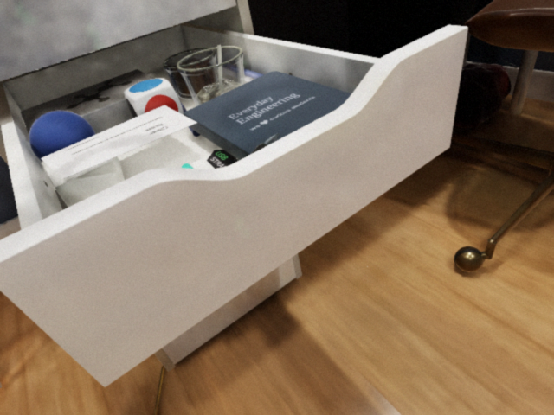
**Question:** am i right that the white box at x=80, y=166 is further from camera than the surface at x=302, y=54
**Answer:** No.

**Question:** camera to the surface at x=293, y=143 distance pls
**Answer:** Close to 0.212 metres.

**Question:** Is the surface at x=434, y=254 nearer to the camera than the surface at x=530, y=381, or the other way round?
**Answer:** That's the surface at x=530, y=381.

